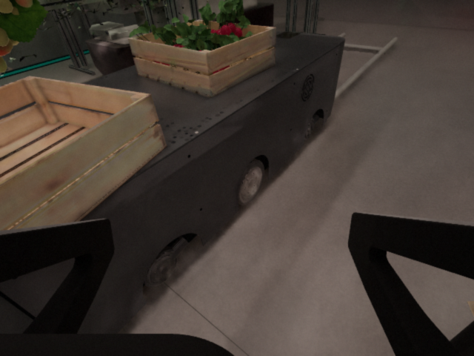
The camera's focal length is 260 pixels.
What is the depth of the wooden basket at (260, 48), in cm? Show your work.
Actual span ~ 56.6 cm
Edges: (136, 68), (275, 57)
Span in the image = sqrt((275 - 136)**2 + (68 - 57)**2) = 139 px
Distance from the camera = focal length * actual span / span in the image = 260 * 56.6 / 139 = 105.9 cm
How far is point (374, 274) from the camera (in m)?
0.080
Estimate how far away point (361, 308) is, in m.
0.785
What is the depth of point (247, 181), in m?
1.040
